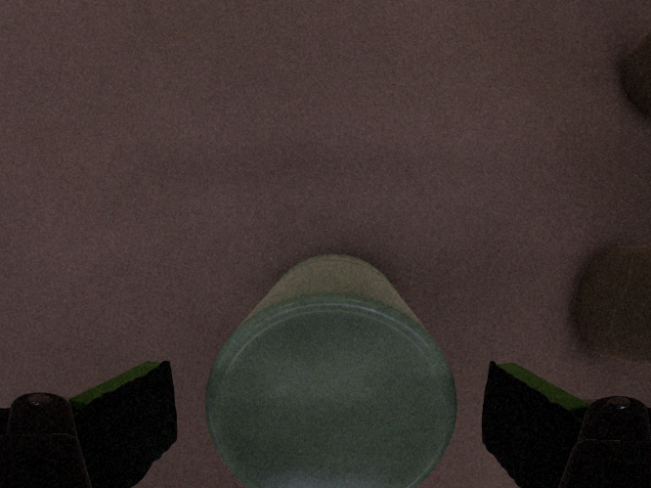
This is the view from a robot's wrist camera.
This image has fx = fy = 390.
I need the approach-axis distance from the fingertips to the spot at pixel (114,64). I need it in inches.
5.8 in
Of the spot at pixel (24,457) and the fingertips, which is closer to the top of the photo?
the fingertips
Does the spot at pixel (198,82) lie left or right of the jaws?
left
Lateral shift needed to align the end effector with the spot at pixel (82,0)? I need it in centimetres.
left 24.5 cm
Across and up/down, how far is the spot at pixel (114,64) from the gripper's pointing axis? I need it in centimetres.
left 18.3 cm and up 19.4 cm
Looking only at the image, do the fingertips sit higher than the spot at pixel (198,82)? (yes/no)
no
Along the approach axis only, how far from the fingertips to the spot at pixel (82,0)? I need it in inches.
5.8 in
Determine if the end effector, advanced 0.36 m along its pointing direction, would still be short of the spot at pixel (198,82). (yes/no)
no
